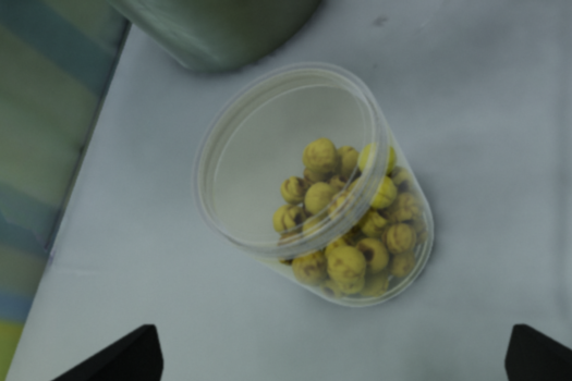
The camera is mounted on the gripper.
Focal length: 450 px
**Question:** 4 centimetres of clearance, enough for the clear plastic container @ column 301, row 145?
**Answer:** no

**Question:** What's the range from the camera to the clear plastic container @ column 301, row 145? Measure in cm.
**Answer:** The estimated depth of the clear plastic container @ column 301, row 145 from the camera is 20.3 centimetres.

